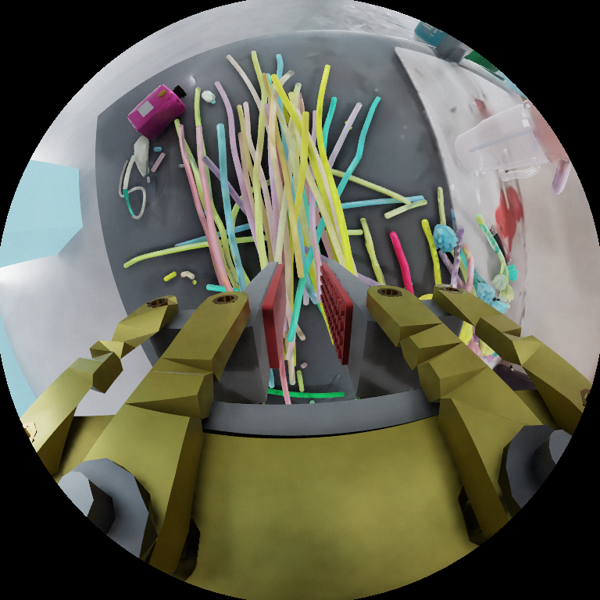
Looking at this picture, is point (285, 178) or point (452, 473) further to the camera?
point (285, 178)

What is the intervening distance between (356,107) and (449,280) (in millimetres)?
250

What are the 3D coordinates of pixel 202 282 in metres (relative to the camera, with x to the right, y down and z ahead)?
(-0.112, -0.020, 0.224)

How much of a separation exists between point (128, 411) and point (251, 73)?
0.334m

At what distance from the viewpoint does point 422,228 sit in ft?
0.713

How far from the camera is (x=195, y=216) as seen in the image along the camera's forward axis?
7.99 inches

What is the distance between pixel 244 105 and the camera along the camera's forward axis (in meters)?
0.163

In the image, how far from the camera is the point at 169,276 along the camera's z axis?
0.702 feet

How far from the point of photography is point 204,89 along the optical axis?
15.2 centimetres

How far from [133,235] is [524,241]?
630mm

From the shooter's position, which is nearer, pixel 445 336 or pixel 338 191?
pixel 445 336

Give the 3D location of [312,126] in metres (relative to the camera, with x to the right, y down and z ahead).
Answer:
(0.014, -0.196, 0.181)

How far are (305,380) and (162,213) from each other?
27.8 centimetres

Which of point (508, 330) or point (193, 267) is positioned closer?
point (508, 330)

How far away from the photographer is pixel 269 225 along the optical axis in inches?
7.46

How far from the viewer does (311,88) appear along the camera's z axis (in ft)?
0.535

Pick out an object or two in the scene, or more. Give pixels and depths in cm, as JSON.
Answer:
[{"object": "light blue stick", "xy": [233, 242], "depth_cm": 19.2}, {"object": "pale purple rod", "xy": [234, 158], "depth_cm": 17.9}, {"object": "clear water bottle", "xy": [471, 148], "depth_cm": 14.8}]

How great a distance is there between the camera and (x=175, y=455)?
0.012 metres
